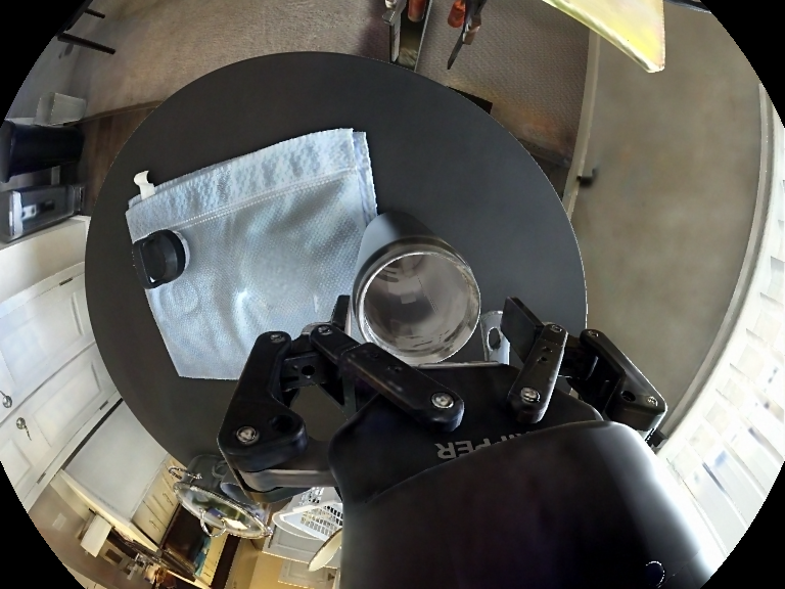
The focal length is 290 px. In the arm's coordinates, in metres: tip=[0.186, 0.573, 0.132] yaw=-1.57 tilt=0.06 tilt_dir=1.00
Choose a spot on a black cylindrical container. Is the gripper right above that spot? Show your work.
Black cylindrical container: at (397, 311)
Where the gripper would land: (408, 239)
Error right in the picture ≈ -0.014 m
Error up in the picture ≈ -0.044 m
Picture right, in the arm's axes = (cos(yaw), sin(yaw)) = (cos(-1.57), sin(-1.57)) = (0.001, -1.000)
Picture up, in the arm's axes = (-sin(yaw), cos(yaw)) = (1.000, 0.001)
Move = error right × picture right + error up × picture up = -0.014 × (0.001, -1.000) + (-0.044) × (1.000, 0.001) = (-0.044, 0.014) m
Goal = tip + move = (0.186, 0.573) + (-0.044, 0.014) = (0.142, 0.587) m
Length of the move = √((-0.044)² + 0.014²) = 0.046 m
Lined up (within 0.02 m)? 0.046 ≥ 0.02, so no
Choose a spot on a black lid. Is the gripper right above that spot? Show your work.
Black lid: at (149, 252)
Where the gripper would land: (408, 239)
Error right in the picture ≈ -0.358 m
Error up in the picture ≈ -0.004 m
Picture right, in the arm's axes = (cos(yaw), sin(yaw)) = (cos(-1.57), sin(-1.57)) = (0.001, -1.000)
Picture up, in the arm's axes = (-sin(yaw), cos(yaw)) = (1.000, 0.001)
Move = error right × picture right + error up × picture up = -0.358 × (0.001, -1.000) + (-0.004) × (1.000, 0.001) = (-0.004, 0.358) m
Goal = tip + move = (0.186, 0.573) + (-0.004, 0.358) = (0.182, 0.931) m
Length of the move = √((-0.004)² + 0.358²) = 0.358 m
Lined up (within 0.02 m)? 0.358 ≥ 0.02, so no
